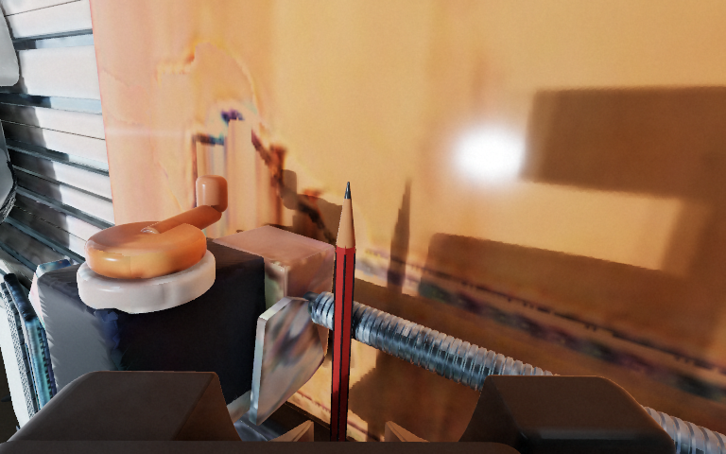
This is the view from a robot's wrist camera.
The camera sees the point at (185, 3) at a depth of 16.6 centimetres.
Comparing the point at (270, 247) with the point at (664, 177), the object at greater depth is the point at (270, 247).
A straight line from the point at (378, 295) to the red pencil located at (337, 398) would be 4.2 centimetres long.
Between the point at (185, 3) and the point at (97, 350), the distance is 16.5 centimetres.
The red pencil located at (337, 398) sits 12.3 centimetres from the camera.
